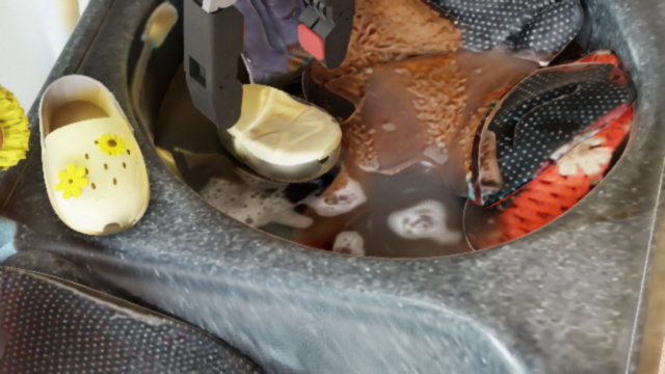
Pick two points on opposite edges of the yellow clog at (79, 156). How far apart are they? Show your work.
Physical span: about 8.2 cm
Edge pixels: (42, 165), (136, 143)
Span in the image = sqrt((136 - 42)^2 + (165 - 143)^2) = 97 px
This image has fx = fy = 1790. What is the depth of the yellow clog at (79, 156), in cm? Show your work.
Depth = focal length * physical span / span in the image = 1790 * 8.2 / 97 = 151.3 cm
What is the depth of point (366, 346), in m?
1.479
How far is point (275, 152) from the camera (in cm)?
161.8
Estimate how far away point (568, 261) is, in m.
1.500
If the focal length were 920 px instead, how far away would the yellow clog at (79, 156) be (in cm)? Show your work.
Depth = focal length * physical span / span in the image = 920 * 8.2 / 97 = 77.8 cm
